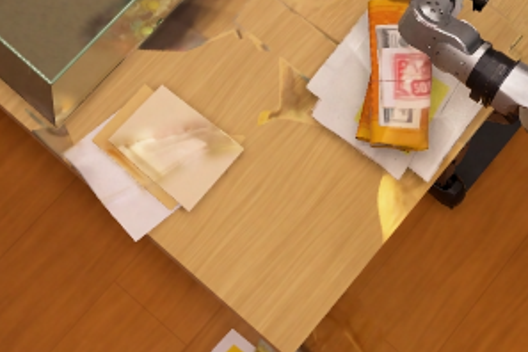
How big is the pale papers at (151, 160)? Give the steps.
Real span ≈ 17.9 cm
Edges: (103, 202), (202, 117)
Span in pixels = sqrt((202 - 103)^2 + (202 - 117)^2) = 130 px
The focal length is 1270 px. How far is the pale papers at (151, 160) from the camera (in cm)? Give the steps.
Depth = focal length * real span / span in pixels = 1270 * 17.9 / 130 = 174.9 cm
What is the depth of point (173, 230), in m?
1.714
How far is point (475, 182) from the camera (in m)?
2.621
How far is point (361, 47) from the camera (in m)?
1.830
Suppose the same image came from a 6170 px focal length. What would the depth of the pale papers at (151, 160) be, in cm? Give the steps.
Depth = focal length * real span / span in pixels = 6170 * 17.9 / 130 = 849.6 cm
